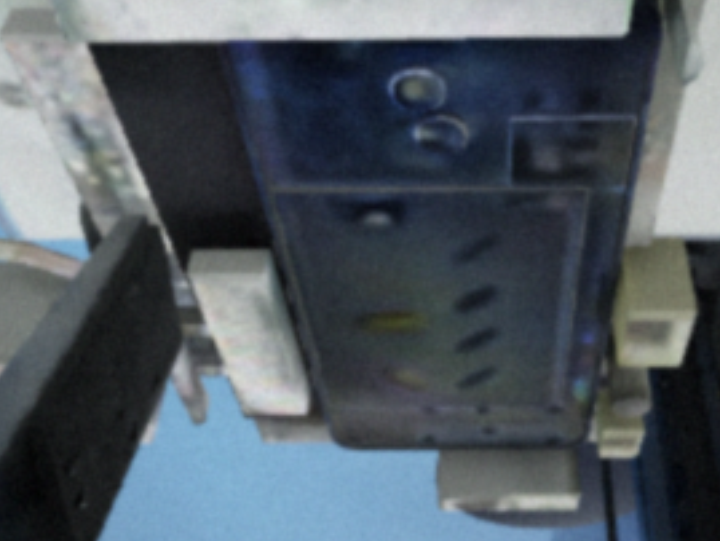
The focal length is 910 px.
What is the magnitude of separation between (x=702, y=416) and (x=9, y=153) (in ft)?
2.524

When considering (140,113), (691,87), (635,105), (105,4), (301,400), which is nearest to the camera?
(105,4)

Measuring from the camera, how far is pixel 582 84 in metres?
0.154

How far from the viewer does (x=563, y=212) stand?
181 millimetres

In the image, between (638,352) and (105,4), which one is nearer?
(105,4)

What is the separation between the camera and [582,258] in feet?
0.637

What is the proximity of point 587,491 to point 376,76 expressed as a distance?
118.3cm

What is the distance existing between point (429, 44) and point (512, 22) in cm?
2.2

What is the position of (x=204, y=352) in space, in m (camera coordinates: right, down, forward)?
(-0.037, 0.019, 0.229)

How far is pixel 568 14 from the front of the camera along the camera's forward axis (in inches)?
5.08

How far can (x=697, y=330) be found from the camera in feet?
3.054

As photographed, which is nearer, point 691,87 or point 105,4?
point 105,4

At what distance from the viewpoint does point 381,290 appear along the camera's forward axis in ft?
0.682

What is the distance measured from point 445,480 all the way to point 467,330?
67 millimetres

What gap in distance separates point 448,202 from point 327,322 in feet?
0.174

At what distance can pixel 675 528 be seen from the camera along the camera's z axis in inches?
31.32

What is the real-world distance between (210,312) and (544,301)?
74 mm

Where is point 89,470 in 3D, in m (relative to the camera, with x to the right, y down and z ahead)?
(-0.033, 0.025, 0.122)

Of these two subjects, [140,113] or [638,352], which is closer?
[140,113]

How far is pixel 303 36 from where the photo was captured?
13.7 centimetres

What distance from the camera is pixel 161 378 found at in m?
0.147

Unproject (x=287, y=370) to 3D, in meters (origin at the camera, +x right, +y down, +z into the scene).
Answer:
(-0.017, 0.023, 0.222)

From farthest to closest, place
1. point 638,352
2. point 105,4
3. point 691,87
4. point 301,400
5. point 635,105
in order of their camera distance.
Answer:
point 691,87 → point 301,400 → point 638,352 → point 635,105 → point 105,4
